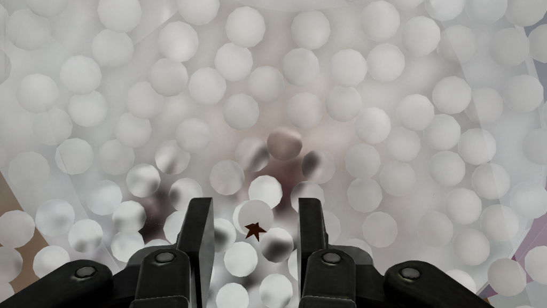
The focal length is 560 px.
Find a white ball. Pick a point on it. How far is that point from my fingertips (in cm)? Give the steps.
Where the fingertips would meet: pixel (255, 223), depth ≈ 18.2 cm
White ball: pixel (256, 224), depth ≈ 18.5 cm
Forward = object depth - fingertip depth = 18.5 - 18.2 = 0.3 cm
Right of the fingertips ≈ 0.0 cm
Down from the fingertips ≈ 0.1 cm
Distance = √(forward² + right² + down²) = √(0.3² + 0.0² + 0.1²) = 0.3 cm
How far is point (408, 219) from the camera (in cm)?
21.5
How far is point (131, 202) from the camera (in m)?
0.20
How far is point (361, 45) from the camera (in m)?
0.19
